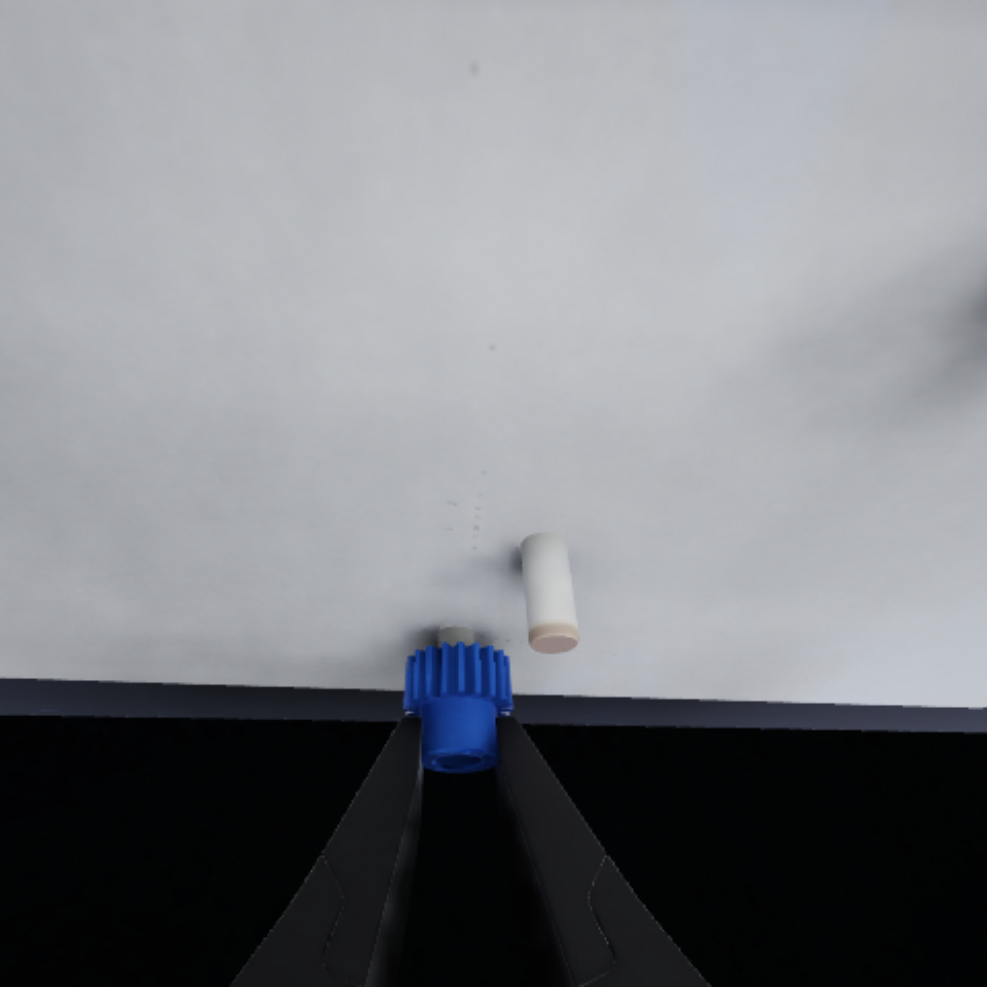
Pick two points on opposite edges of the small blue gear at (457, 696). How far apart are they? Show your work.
True size: about 2.6 cm
Edge pixels: (457, 644), (457, 772)
Size in the image = 772 - 644 = 128 px
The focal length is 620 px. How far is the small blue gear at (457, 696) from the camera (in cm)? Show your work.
Depth = focal length * true size / size in the image = 620 * 2.6 / 128 = 12.6 cm
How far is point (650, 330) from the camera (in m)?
0.068
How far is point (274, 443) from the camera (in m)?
0.083
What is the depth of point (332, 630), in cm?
13.2
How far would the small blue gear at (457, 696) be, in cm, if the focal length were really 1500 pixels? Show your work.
Depth = focal length * true size / size in the image = 1500 * 2.6 / 128 = 30.5 cm
